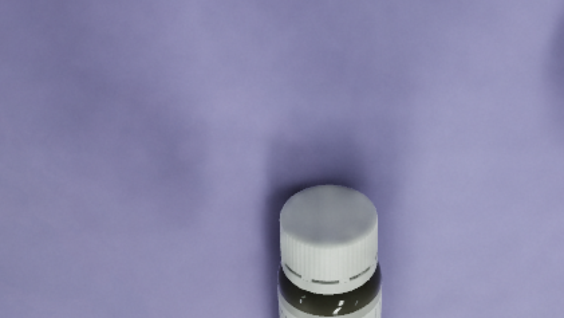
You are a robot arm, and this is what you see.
### which of the white vial @ (344, 262) and point (152, 235) does the camera see from farther away
A: point (152, 235) B: the white vial @ (344, 262)
A: point (152, 235)

### which of point (247, 289) and point (334, 263) does the camera see from farther away
A: point (247, 289) B: point (334, 263)
A: point (247, 289)

### which of point (103, 281) and point (111, 35) does the camera see from farther away
A: point (111, 35) B: point (103, 281)
B: point (103, 281)

### Any idea how far point (3, 109) is from the white vial @ (344, 262)?
A: 30 centimetres B: 16 centimetres C: 8 centimetres
C: 8 centimetres

